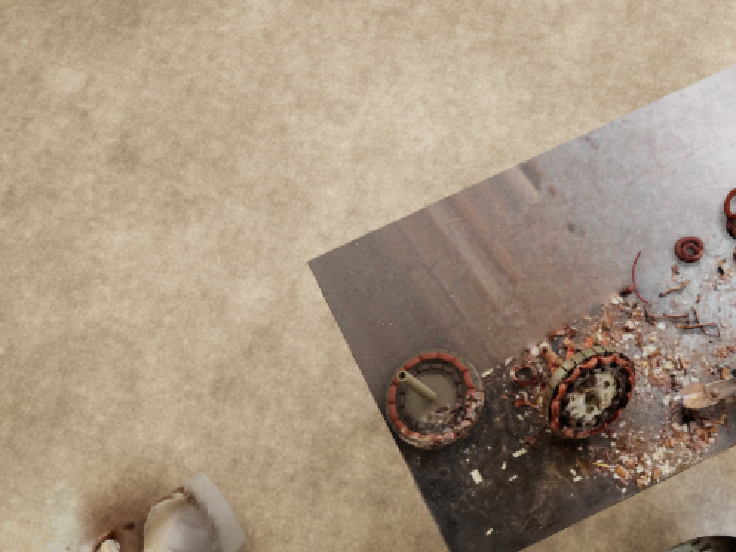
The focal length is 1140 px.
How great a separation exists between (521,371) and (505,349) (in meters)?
0.044

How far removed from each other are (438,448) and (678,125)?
68.4 centimetres

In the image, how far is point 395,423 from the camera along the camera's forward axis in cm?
173.5

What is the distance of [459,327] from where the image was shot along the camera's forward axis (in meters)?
1.822

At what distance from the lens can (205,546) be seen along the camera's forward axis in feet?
8.097

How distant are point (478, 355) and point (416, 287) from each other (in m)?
0.151

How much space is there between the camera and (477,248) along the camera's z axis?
6.127 ft

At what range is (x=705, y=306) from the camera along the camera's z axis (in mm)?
1813

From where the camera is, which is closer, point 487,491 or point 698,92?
point 487,491

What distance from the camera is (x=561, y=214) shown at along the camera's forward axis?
1881 millimetres

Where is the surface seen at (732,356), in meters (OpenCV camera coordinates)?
(0.565, 0.125, 1.782)

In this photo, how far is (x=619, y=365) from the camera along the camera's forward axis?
5.496ft

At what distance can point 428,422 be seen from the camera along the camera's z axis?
5.642ft

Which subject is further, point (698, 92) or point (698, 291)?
point (698, 92)

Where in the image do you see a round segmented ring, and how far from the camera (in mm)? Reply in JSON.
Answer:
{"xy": [439, 413], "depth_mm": 1717}

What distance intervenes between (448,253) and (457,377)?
24.2cm

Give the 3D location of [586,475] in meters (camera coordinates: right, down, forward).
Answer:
(0.330, 0.301, 1.729)

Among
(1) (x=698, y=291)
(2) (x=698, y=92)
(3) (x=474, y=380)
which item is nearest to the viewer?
(3) (x=474, y=380)
